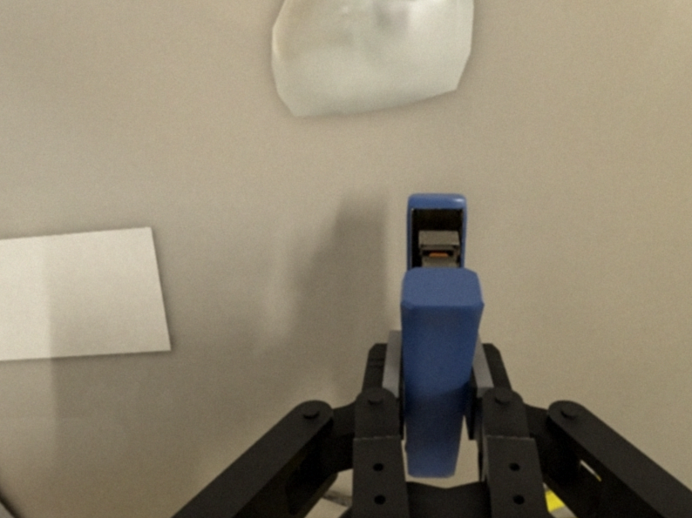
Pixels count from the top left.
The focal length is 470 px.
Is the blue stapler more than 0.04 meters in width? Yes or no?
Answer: No.
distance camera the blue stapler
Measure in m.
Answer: 0.139 meters.
